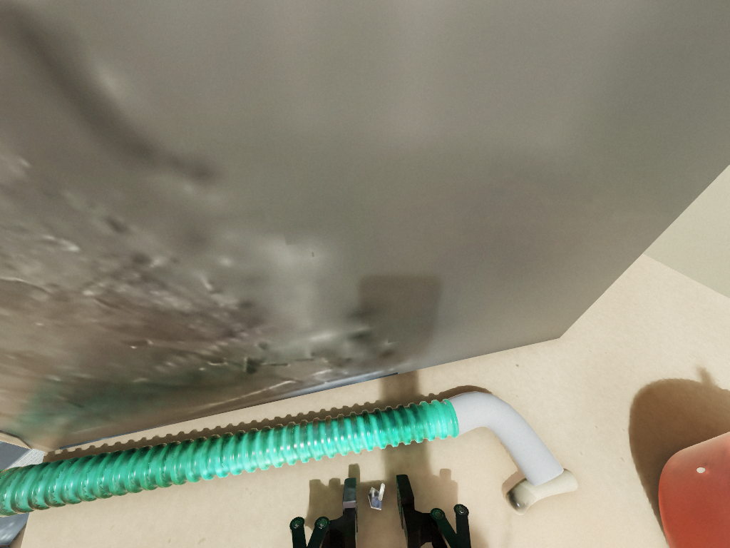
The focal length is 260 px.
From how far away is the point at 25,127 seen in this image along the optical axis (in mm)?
66

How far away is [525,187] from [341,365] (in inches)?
6.16

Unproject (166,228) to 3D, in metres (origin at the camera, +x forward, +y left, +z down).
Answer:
(0.092, 0.069, -0.016)

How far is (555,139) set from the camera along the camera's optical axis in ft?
0.33

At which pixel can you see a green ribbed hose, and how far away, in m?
(341, 429), 0.174 m

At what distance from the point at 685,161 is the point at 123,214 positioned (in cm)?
23.5

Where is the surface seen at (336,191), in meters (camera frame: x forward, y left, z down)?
(0.096, 0.011, -0.030)

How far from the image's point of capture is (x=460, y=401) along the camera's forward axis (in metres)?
0.19

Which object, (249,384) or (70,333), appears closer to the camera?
(70,333)

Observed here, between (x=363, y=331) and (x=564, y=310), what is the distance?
0.17m

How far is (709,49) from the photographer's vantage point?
9.0 centimetres

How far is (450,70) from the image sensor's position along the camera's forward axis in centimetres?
7.8

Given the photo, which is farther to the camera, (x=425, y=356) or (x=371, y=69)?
(x=425, y=356)

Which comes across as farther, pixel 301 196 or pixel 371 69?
pixel 301 196

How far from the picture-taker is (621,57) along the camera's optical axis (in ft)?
0.28

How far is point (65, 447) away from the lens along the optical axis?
7.30 inches

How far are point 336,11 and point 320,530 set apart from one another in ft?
0.67

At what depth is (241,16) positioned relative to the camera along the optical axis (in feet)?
0.20
